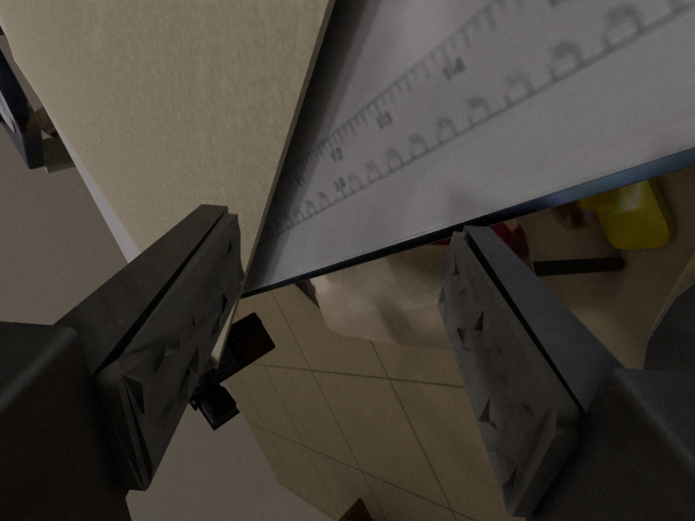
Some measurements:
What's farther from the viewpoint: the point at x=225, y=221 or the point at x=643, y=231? The point at x=643, y=231.
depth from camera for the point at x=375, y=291 66.9 cm.
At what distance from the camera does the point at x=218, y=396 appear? 35.9 cm.
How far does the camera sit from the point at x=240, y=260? 6.8 cm.
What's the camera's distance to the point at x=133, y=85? 20.2 cm.
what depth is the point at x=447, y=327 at 6.4 cm.
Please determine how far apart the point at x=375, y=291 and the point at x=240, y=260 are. 60.7 cm.
